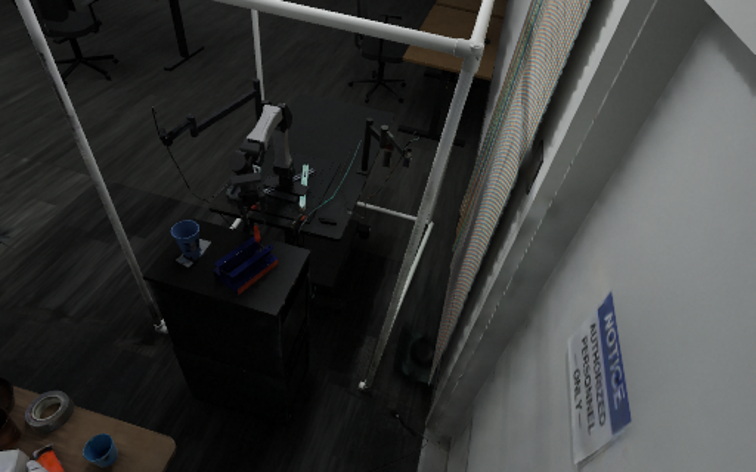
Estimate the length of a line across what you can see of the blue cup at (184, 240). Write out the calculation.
Actual size ≈ 14.7 cm
Opposite edges: (171, 227), (200, 256)
Size in the image = √((200 − 171)² + (256 − 227)²) = 41 px
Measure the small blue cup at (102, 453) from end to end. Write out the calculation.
Actual size ≈ 9.9 cm
Opposite edges: (89, 439), (112, 463)
Size in the image = √((112 − 89)² + (463 − 439)²) = 33 px
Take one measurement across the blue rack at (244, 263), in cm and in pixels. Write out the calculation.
Actual size ≈ 21.3 cm
Opposite edges: (221, 282), (270, 244)
Size in the image = √((270 − 221)² + (282 − 244)²) = 62 px
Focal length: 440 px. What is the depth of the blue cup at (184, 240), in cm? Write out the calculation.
Distance from the camera = focal length × actual size ÷ size in the image = 440 × 14.7 ÷ 41 = 157.8 cm
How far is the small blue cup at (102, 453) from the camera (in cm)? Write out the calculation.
Distance from the camera = focal length × actual size ÷ size in the image = 440 × 9.9 ÷ 33 = 132.0 cm
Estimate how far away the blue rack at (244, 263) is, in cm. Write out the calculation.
Distance from the camera = focal length × actual size ÷ size in the image = 440 × 21.3 ÷ 62 = 151.2 cm
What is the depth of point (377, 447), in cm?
213.5
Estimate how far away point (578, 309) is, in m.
1.020
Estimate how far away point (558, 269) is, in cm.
123.5
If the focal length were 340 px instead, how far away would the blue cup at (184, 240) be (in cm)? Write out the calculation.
Distance from the camera = focal length × actual size ÷ size in the image = 340 × 14.7 ÷ 41 = 121.9 cm
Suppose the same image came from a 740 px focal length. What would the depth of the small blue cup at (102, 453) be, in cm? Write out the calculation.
Distance from the camera = focal length × actual size ÷ size in the image = 740 × 9.9 ÷ 33 = 222.0 cm
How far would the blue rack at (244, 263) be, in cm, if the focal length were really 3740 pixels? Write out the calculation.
Distance from the camera = focal length × actual size ÷ size in the image = 3740 × 21.3 ÷ 62 = 1284.9 cm
